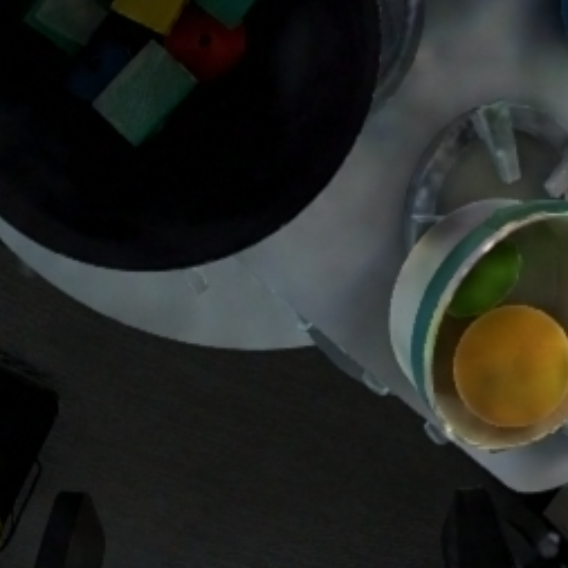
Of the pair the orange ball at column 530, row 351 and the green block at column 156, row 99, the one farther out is the orange ball.
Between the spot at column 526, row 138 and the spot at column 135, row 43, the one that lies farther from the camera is the spot at column 526, row 138.
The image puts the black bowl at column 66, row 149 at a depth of 243 mm.
